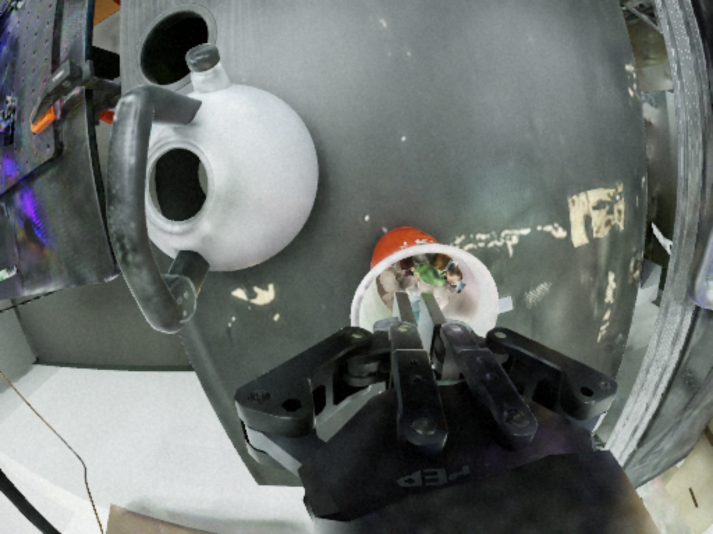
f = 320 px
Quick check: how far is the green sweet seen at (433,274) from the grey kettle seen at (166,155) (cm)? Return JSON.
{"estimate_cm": 21.7}
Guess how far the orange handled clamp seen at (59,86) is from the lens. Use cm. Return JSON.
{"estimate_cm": 15.5}
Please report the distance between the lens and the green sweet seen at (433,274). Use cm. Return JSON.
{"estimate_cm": 18.1}
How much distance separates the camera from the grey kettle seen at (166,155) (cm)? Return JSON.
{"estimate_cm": 20.8}
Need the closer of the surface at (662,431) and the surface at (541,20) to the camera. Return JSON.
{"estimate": "surface at (541,20)"}
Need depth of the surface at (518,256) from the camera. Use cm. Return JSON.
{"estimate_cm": 25.0}
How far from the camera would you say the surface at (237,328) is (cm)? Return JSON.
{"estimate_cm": 27.6}
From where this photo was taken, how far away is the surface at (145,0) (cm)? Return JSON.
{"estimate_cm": 17.6}
